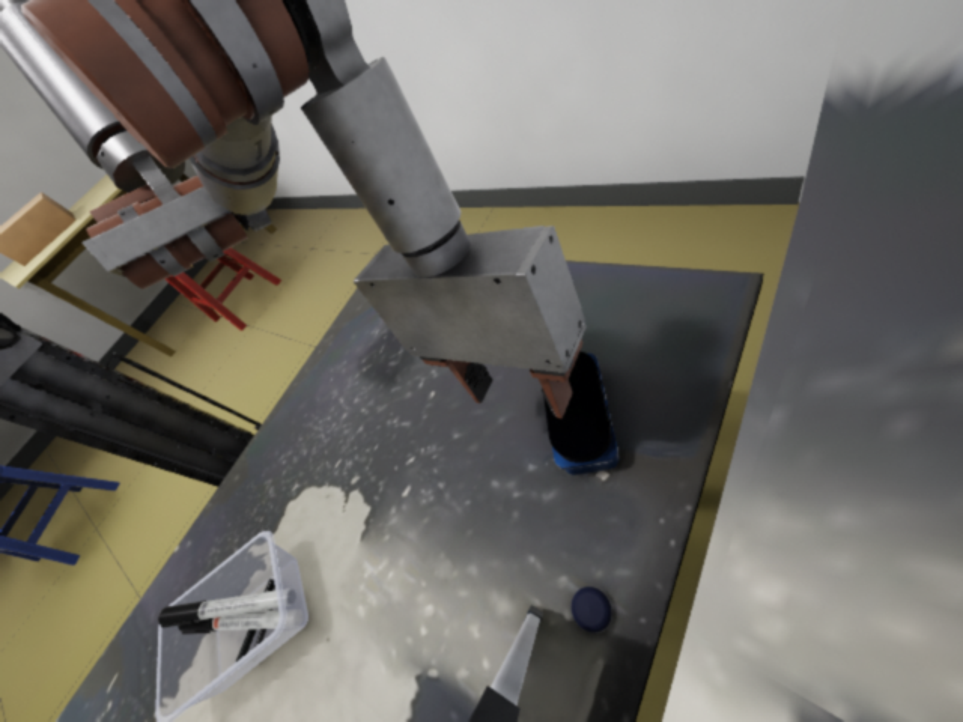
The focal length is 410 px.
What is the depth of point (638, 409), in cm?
42.6
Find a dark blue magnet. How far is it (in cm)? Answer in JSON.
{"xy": [589, 599], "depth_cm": 34.7}
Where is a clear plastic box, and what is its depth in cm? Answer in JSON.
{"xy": [194, 658], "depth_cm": 46.2}
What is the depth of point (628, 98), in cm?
129.4
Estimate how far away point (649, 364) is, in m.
0.447
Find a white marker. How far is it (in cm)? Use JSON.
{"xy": [218, 624], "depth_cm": 45.7}
